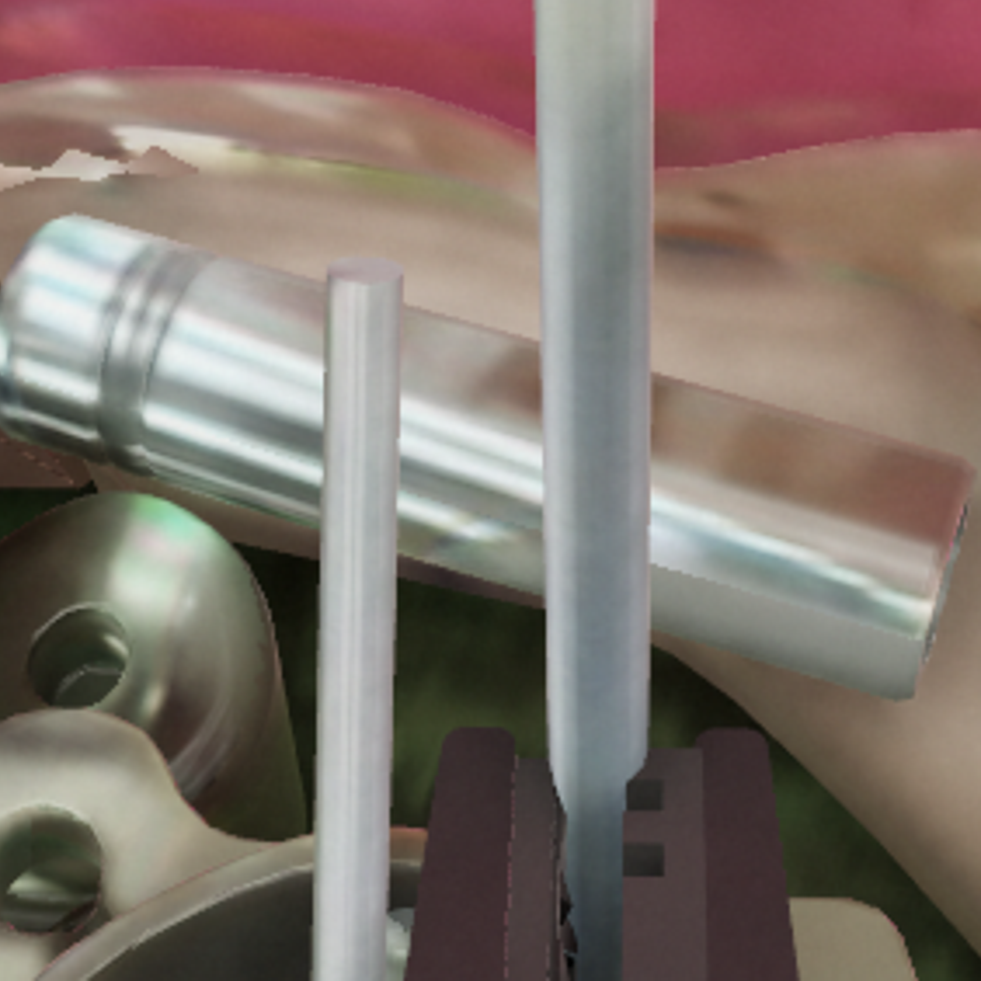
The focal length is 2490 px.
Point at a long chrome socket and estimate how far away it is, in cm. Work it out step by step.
Position in the image: (130, 387)
Edges: (139, 476), (204, 247)
Apparent span = √((204 - 139)² + (476 - 247)²) = 238 px
Real span ≈ 2.4 cm
Depth = focal length · real span / apparent span = 2490 · 2.4 / 238 = 25.1 cm
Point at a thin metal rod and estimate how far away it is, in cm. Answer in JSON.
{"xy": [579, 391], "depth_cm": 10.9}
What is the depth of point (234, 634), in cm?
23.9
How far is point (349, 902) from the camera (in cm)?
16.6
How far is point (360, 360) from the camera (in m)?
0.151
